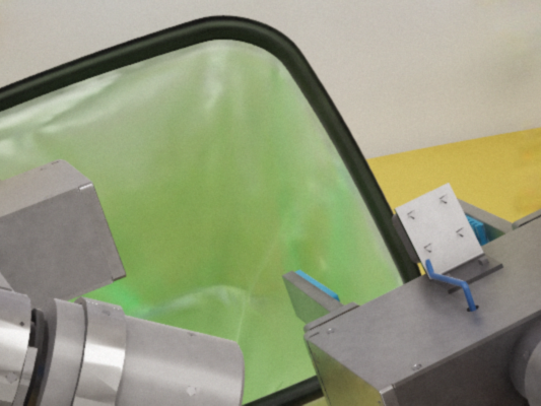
Between pixel [135, 403] and pixel [78, 127], the one closer to the camera is pixel [135, 403].
Between pixel [537, 366] and pixel [326, 266], the one closer to the camera is pixel [537, 366].
Between pixel [318, 106] and pixel [43, 181], the one closer to the camera is pixel [43, 181].
Pixel [174, 404] sits 32.1 inches from the camera.
The real-world distance between pixel [326, 266] and pixel [174, 404] is approximately 15.2 inches.
